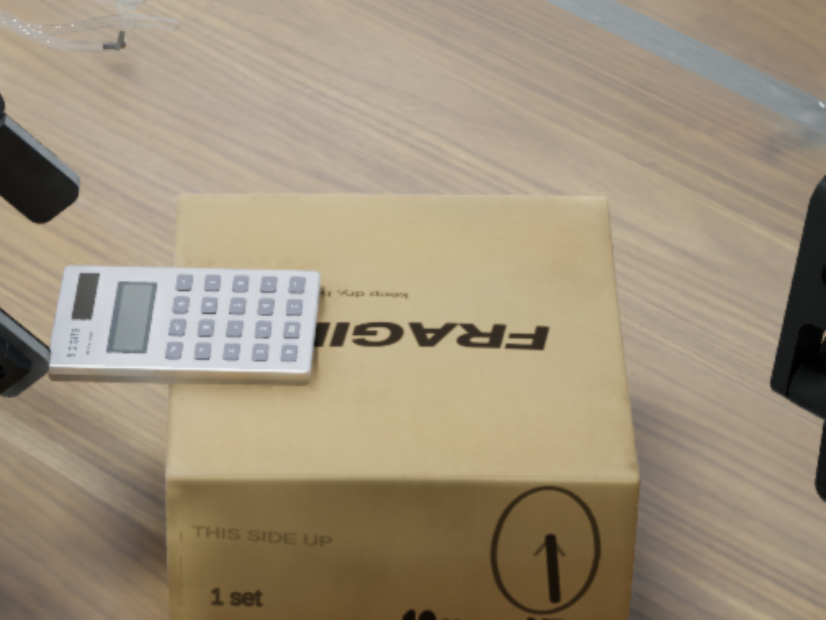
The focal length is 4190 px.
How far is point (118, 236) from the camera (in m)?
1.57
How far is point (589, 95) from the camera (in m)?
1.65
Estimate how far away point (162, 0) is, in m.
1.70
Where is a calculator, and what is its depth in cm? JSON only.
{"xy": [151, 334], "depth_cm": 137.7}
